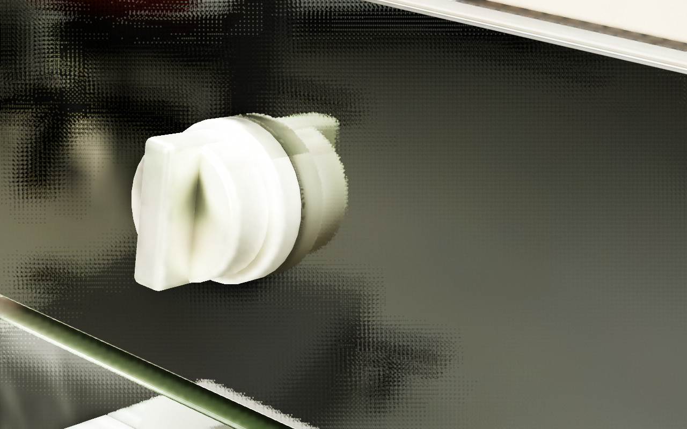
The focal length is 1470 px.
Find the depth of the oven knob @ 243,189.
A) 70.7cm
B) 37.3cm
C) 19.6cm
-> B
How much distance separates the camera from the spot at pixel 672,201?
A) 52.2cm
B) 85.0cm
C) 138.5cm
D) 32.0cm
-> D
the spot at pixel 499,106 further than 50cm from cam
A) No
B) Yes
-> A
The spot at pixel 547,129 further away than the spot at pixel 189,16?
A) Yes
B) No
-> B
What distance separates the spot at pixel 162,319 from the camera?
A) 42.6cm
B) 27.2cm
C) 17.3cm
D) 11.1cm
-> A
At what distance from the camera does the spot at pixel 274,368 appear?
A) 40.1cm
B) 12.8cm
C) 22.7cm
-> A
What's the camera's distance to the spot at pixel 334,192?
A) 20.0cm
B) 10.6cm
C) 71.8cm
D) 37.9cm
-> D
